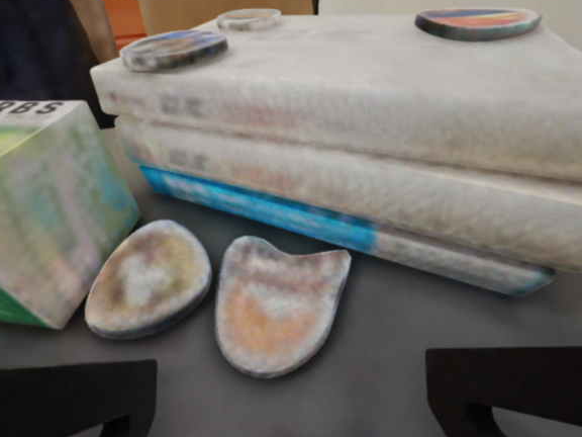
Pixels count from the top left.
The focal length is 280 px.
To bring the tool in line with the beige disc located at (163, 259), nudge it left.
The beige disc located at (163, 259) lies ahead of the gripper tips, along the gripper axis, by 6.8 cm.
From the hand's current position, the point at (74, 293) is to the left.
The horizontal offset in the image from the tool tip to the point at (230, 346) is 2.0 cm left.
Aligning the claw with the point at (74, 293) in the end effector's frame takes 9.6 cm left and 1.1 cm up.
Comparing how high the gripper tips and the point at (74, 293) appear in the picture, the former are lower.
